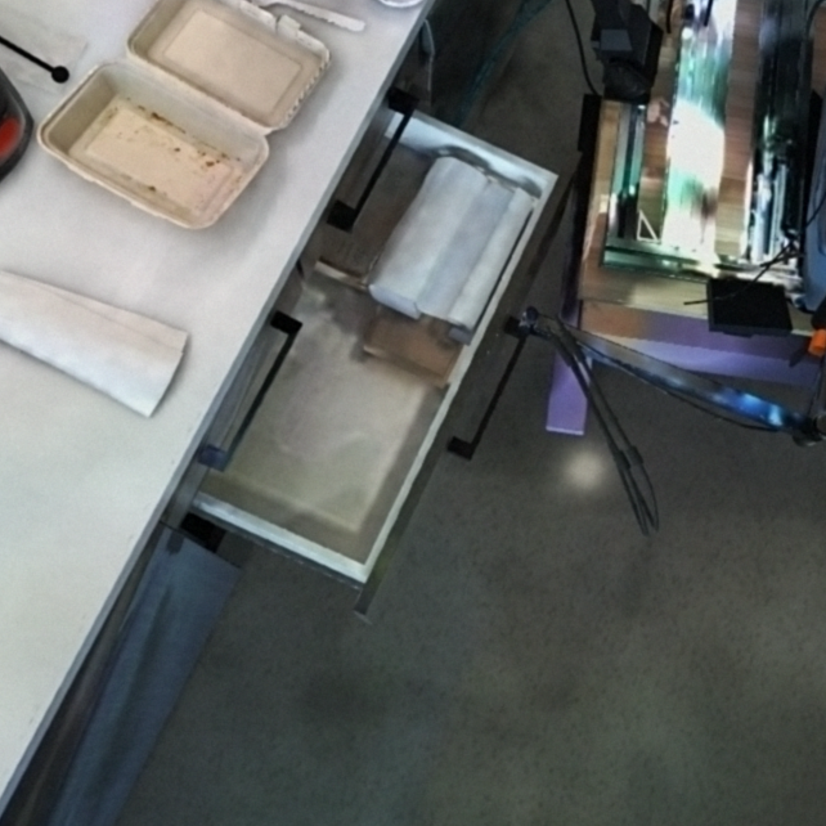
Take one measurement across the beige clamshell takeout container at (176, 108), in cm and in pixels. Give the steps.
Real size ≈ 22.4 cm
Edge pixels: (126, 50), (264, 161)
Size in the image = sqrt((264 - 126)^2 + (161 - 50)^2) = 177 px
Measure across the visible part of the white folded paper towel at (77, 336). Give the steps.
Real size ≈ 9.0 cm
Edge pixels: (60, 368), (96, 301)
Size in the image = sqrt((96 - 60)^2 + (368 - 301)^2) = 76 px
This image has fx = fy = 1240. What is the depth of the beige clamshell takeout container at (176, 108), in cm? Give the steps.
Distance = focal length * real size / size in the image = 1240 * 22.4 / 177 = 156.9 cm
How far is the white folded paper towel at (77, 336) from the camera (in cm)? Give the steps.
Distance = focal length * real size / size in the image = 1240 * 9.0 / 76 = 146.8 cm
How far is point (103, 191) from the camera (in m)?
1.525
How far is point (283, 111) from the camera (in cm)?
157.1
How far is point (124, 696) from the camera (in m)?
1.763
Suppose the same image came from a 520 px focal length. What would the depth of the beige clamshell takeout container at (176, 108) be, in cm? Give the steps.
Distance = focal length * real size / size in the image = 520 * 22.4 / 177 = 65.8 cm
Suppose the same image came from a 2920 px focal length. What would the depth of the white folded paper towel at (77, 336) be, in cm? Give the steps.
Distance = focal length * real size / size in the image = 2920 * 9.0 / 76 = 345.8 cm
